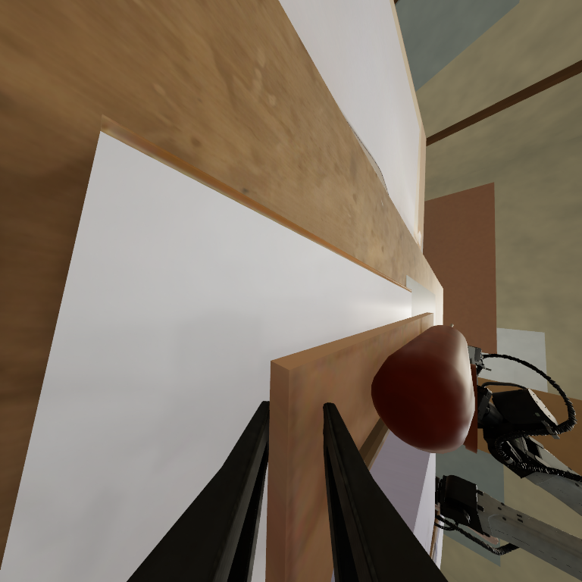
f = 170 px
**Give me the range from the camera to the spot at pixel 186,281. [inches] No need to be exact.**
Close to 4 in.

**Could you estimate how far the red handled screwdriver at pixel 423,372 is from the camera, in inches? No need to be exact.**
That's 4 in.

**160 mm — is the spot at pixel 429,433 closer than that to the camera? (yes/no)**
Yes.

